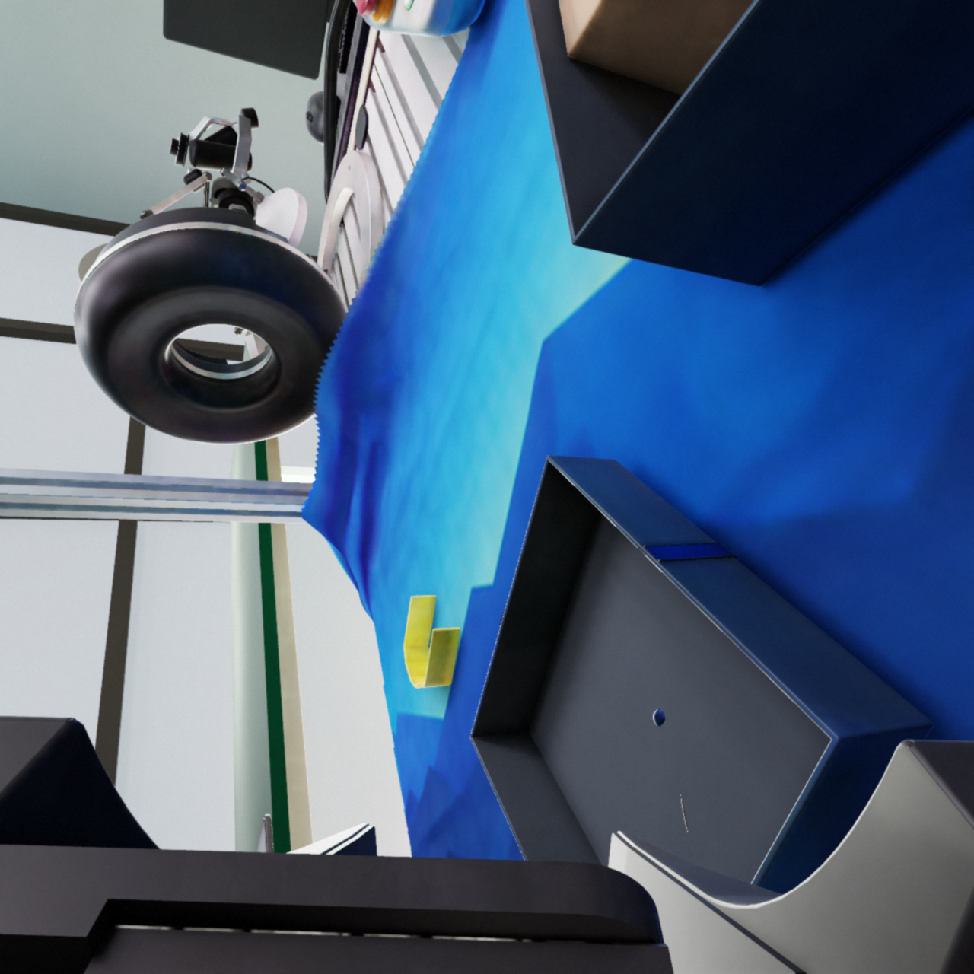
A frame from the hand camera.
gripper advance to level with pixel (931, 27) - 6.8 centimeters
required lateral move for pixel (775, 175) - Right
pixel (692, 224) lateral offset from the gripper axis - 5.4 centimeters to the right
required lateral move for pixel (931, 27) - Right
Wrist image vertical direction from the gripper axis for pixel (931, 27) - Up
